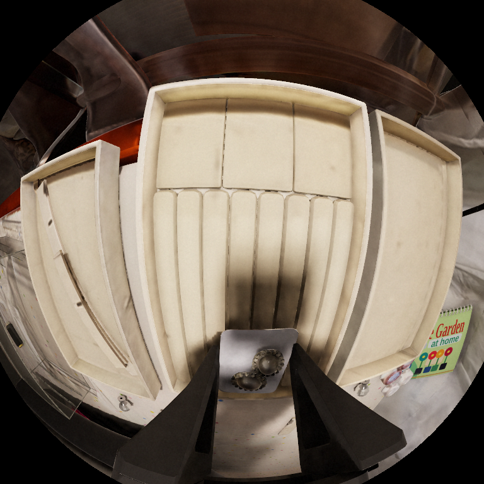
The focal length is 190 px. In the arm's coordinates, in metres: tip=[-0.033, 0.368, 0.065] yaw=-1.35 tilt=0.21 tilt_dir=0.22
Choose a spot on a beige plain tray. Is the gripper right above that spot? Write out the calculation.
Beige plain tray: at (85, 211)
Going straight down, the gripper lands at: (253, 330)
Offset right in the image ≈ -0.126 m
Offset up in the image ≈ 0.082 m
Image right, in the arm's axes = (cos(yaw), sin(yaw)) = (cos(-1.35), sin(-1.35)) = (0.219, -0.976)
Image up, in the arm's axes = (-sin(yaw), cos(yaw)) = (0.976, 0.219)
Move = offset right × image right + offset up × image up = -0.126 × (0.219, -0.976) + 0.082 × (0.976, 0.219) = (0.052, 0.141) m
Goal = tip + move = (-0.033, 0.368) + (0.052, 0.141) = (0.019, 0.509) m
Length of the move = √(0.052² + 0.141²) = 0.150 m
Lined up (within 0.02 m)? 0.150 ≥ 0.02, so no
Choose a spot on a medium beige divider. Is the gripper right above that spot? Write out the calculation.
Medium beige divider: at (72, 293)
Going straight down, the gripper lands at: (253, 330)
Offset right in the image ≈ -0.153 m
Offset up in the image ≈ 0.015 m
Image right, in the arm's axes = (cos(yaw), sin(yaw)) = (cos(-1.35), sin(-1.35)) = (0.219, -0.976)
Image up, in the arm's axes = (-sin(yaw), cos(yaw)) = (0.976, 0.219)
Move = offset right × image right + offset up × image up = -0.153 × (0.219, -0.976) + 0.015 × (0.976, 0.219) = (-0.019, 0.153) m
Goal = tip + move = (-0.033, 0.368) + (-0.019, 0.153) = (-0.052, 0.521) m
Length of the move = √((-0.019)² + 0.153²) = 0.154 m
Lined up (within 0.02 m)? 0.154 ≥ 0.02, so no
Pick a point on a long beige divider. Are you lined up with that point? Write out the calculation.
Long beige divider: at (54, 233)
Going straight down, the gripper lands at: (253, 330)
Offset right in the image ≈ -0.173 m
Offset up in the image ≈ 0.066 m
Image right, in the arm's axes = (cos(yaw), sin(yaw)) = (cos(-1.35), sin(-1.35)) = (0.219, -0.976)
Image up, in the arm's axes = (-sin(yaw), cos(yaw)) = (0.976, 0.219)
Move = offset right × image right + offset up × image up = -0.173 × (0.219, -0.976) + 0.066 × (0.976, 0.219) = (0.027, 0.183) m
Goal = tip + move = (-0.033, 0.368) + (0.027, 0.183) = (-0.006, 0.551) m
Length of the move = √(0.027² + 0.183²) = 0.185 m
Lined up (within 0.02 m)? 0.185 ≥ 0.02, so no
